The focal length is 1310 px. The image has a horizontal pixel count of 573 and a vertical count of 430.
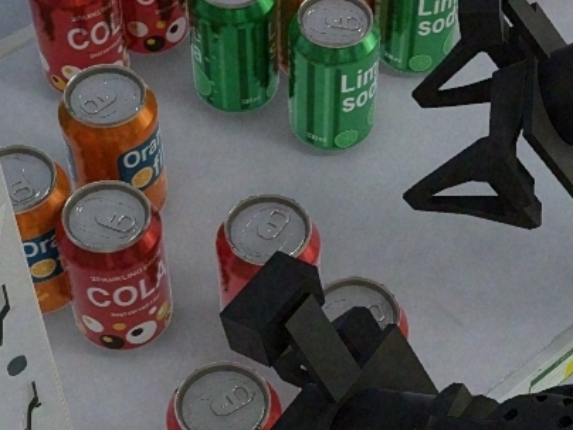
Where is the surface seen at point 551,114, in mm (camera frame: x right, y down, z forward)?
(149, -57, 729)

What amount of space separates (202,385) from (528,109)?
0.241 meters

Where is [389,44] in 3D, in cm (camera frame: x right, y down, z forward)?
(8.1, -13.4, 103.3)

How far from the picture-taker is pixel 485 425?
1.693ft

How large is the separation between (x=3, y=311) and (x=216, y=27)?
545mm

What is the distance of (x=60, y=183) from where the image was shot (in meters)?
0.849

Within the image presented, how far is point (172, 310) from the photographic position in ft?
2.965

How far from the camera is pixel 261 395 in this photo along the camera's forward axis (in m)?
0.749

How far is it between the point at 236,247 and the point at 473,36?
0.212 metres

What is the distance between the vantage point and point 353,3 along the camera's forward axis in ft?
3.114

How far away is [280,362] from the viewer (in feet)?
2.286

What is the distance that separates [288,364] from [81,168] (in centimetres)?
27.7

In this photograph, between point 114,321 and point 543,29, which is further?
point 114,321

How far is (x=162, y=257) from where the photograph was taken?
0.847 metres

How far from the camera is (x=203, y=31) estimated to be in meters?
0.963
